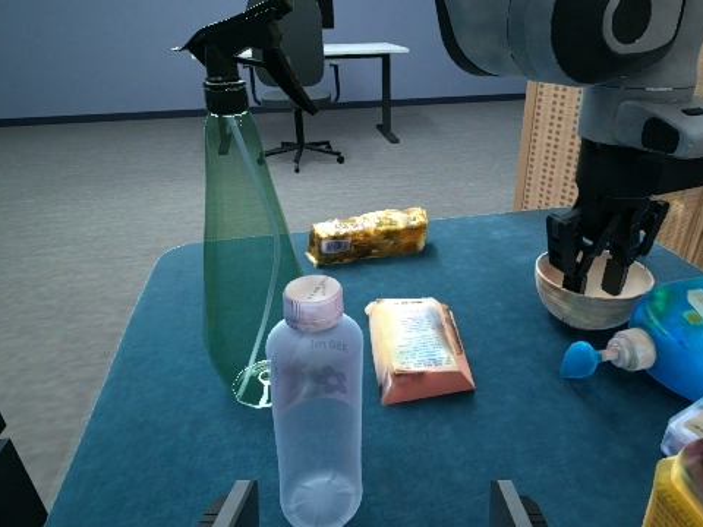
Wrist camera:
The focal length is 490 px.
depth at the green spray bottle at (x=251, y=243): 0.364m
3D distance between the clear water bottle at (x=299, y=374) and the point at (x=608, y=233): 0.343m
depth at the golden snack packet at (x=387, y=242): 0.660m
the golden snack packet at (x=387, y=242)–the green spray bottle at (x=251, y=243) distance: 0.320m
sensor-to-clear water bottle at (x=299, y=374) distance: 0.261m
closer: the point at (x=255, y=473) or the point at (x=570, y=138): The point at (x=255, y=473)
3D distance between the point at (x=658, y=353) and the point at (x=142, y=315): 0.528m
